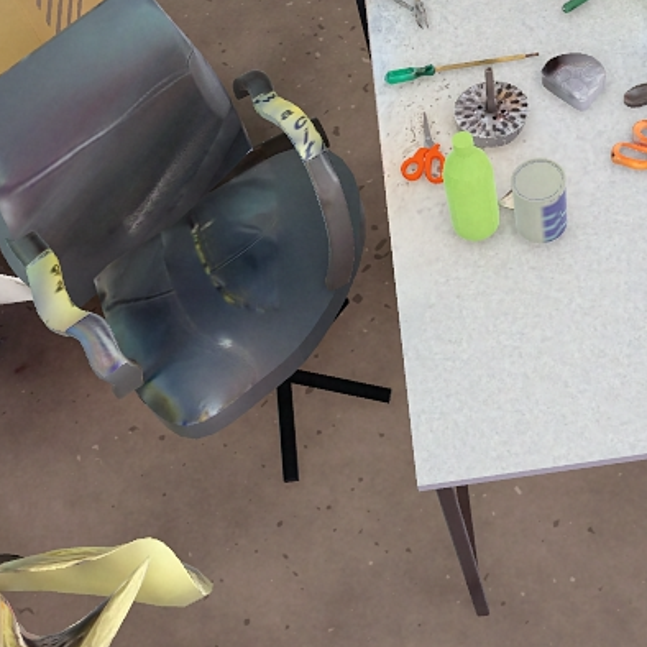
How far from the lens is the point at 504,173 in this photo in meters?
2.008

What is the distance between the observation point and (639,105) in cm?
201.6

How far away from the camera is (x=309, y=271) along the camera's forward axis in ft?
7.661

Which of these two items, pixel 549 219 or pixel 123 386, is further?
pixel 123 386

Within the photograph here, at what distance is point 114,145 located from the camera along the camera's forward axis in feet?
7.578

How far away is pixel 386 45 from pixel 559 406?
83.4cm

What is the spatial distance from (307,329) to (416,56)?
0.561m

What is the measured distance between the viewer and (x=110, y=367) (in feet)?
7.028

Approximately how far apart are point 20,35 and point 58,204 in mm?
386

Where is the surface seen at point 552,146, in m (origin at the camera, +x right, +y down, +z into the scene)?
(0.399, -0.308, 2.015)

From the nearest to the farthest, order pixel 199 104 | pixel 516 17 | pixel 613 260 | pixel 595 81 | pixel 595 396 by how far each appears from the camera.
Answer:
pixel 595 396, pixel 613 260, pixel 595 81, pixel 516 17, pixel 199 104

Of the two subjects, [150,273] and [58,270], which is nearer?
[58,270]

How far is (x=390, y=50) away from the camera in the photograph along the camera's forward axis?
2.209 meters

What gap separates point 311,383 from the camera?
9.012 feet

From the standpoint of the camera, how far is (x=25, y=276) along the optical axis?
2409 mm

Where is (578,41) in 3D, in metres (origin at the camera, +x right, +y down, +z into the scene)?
(0.469, -0.517, 2.124)

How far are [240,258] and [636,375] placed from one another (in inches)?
36.26
